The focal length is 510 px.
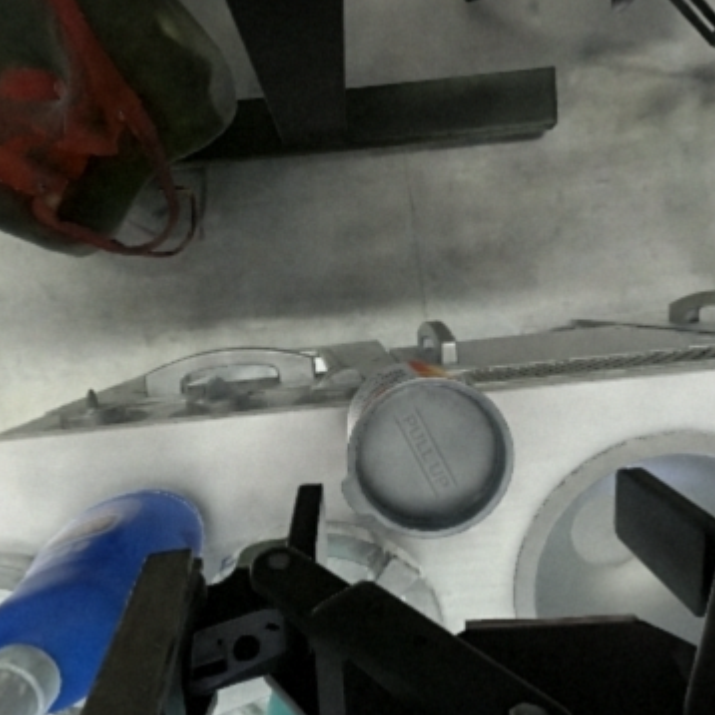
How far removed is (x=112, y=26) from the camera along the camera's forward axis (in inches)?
17.74

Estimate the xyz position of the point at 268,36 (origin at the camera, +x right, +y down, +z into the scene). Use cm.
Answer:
(-6.7, -24.0, 38.4)

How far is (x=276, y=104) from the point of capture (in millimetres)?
511

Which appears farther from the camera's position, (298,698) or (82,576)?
(82,576)

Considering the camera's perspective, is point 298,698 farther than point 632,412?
No

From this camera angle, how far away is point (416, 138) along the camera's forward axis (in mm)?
644

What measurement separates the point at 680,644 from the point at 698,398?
21.6 centimetres

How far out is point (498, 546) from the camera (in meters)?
0.268

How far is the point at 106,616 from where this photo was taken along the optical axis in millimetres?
172

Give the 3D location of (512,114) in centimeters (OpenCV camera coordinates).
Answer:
(19.0, -29.9, 64.2)

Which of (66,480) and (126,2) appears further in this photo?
(126,2)

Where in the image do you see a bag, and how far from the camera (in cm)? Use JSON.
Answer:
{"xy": [8, 82], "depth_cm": 53.2}

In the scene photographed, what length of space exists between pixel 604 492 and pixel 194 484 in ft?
0.824

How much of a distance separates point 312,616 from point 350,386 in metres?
0.205

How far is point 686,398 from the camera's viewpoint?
10.31 inches

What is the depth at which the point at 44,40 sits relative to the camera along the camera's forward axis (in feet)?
1.776

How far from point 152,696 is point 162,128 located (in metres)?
0.495

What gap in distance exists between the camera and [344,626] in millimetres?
81
